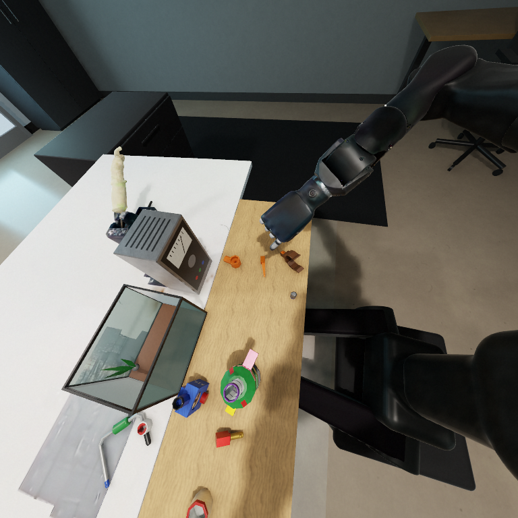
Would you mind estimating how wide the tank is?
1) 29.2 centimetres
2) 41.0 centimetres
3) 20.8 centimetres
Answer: 3
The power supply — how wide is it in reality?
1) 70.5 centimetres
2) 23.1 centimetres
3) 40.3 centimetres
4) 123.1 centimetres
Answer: 2
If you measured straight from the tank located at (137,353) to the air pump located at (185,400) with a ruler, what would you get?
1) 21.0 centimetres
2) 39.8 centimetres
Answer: 1
